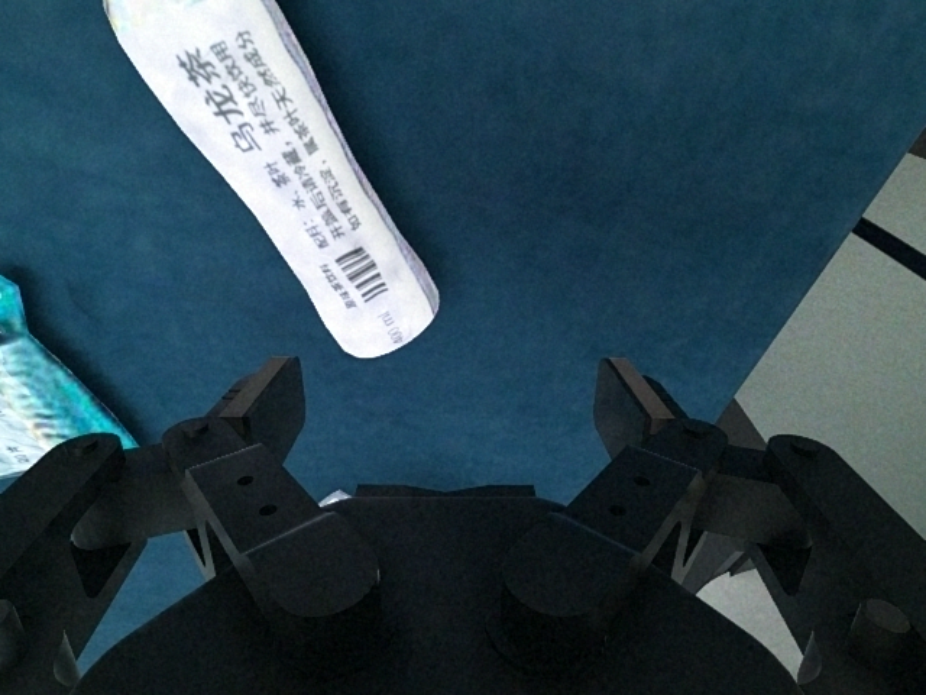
- shift to point the fingers at the white bottle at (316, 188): Left 6 cm; up 5 cm
- the surface at (148, 65) separation from fingertips: 17 cm
- the surface at (320, 207) separation from fingertips: 12 cm
